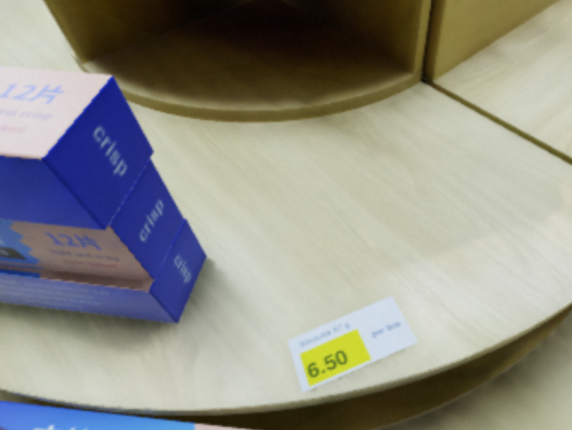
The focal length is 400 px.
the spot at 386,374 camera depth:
24.2 cm.
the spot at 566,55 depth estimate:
42.6 cm.
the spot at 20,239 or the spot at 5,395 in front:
The spot at 20,239.
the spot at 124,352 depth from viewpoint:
28.3 cm.
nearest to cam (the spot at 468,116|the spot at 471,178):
The spot at 471,178.
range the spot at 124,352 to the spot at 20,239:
9.0 cm.
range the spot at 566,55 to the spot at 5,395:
68.8 cm.
